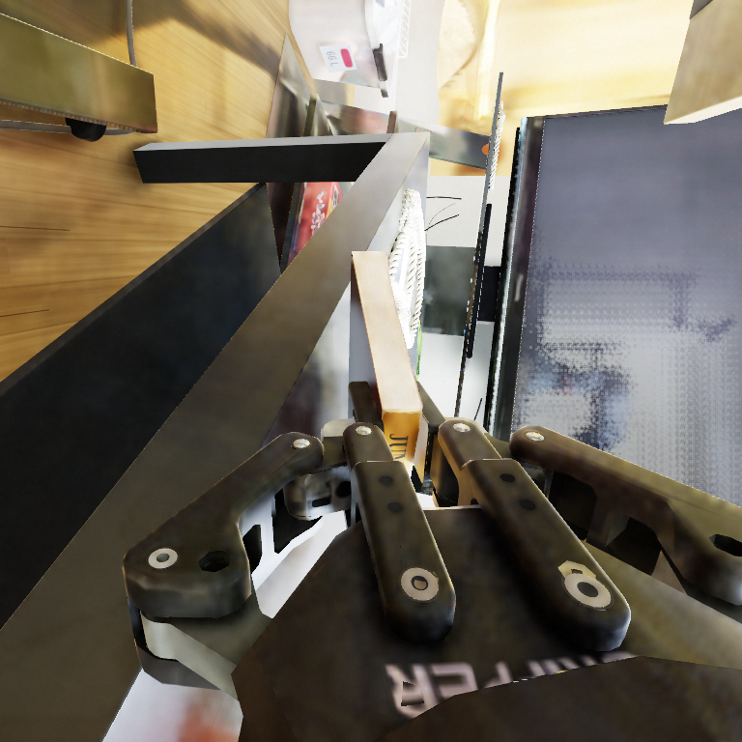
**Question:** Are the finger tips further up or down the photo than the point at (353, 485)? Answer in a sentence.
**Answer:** In the photo, the finger tips appear further up.

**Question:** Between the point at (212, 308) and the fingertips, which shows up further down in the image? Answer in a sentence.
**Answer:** The fingertips are further down in the image.

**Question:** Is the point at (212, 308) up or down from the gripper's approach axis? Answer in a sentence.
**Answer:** In gripper coordinates, the vertical direction toward the point at (212, 308) is down.

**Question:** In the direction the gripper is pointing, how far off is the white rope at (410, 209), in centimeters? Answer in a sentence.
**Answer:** Looking down the gripper's axis, the fingertips are behind the white rope at (410, 209) by 31.0 cm.

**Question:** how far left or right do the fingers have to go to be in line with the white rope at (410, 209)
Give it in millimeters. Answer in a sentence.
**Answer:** The left/right displacement of the white rope at (410, 209) relative to the tool tip is 80 mm right.

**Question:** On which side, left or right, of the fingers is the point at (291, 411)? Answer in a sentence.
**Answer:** To bring the tool in line with the point at (291, 411), nudge it left.

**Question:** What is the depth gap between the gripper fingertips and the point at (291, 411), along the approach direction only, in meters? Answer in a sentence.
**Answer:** Along where the gripper points, the separation between its tips and the point at (291, 411) is 0.039 m.

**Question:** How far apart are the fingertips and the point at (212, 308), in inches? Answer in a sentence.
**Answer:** Measured at the fingertips, my distance to the point at (212, 308) is 17.0 in.

